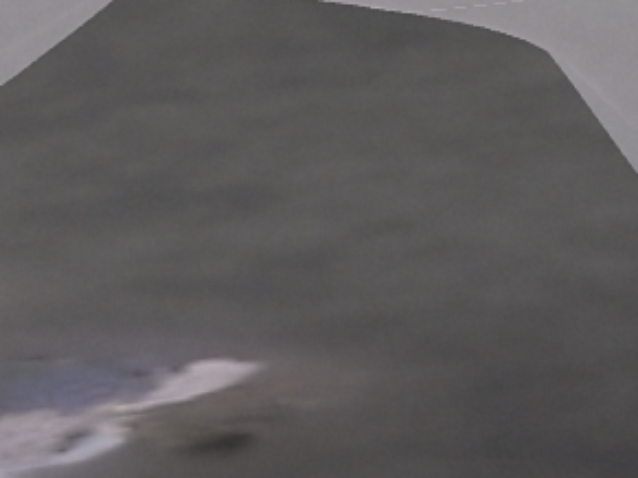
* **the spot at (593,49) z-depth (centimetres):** 114.7
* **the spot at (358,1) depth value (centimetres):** 115.0
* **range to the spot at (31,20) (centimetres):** 129.0
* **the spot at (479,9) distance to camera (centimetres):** 114.1
